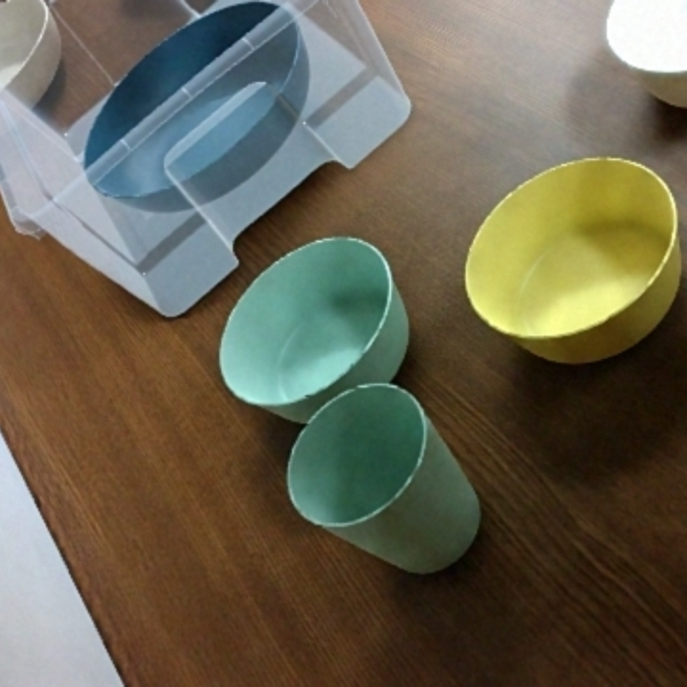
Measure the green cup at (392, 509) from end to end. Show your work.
Physical size ~ 10.0 cm
Endpoints: (324, 406), (434, 572)
Apparent size = sqrt((434 - 324)**2 + (572 - 406)**2) = 199 px
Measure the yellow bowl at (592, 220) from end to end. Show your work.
Physical size ~ 11.9 cm
Endpoints: (468, 261), (681, 261)
Apparent size = 681 - 468 = 213 px
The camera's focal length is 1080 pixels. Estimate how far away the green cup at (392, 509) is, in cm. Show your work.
Distance = focal length * physical size / apparent size = 1080 * 10.0 / 199 = 54.3 cm
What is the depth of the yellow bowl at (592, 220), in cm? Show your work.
Distance = focal length * physical size / apparent size = 1080 * 11.9 / 213 = 60.3 cm
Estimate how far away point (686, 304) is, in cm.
57.3
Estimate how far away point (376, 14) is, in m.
0.88
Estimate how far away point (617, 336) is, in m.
0.55
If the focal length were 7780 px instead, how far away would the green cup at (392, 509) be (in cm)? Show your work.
Distance = focal length * physical size / apparent size = 7780 * 10.0 / 199 = 391.0 cm
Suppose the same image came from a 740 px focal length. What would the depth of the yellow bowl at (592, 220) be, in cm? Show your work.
Distance = focal length * physical size / apparent size = 740 * 11.9 / 213 = 41.3 cm
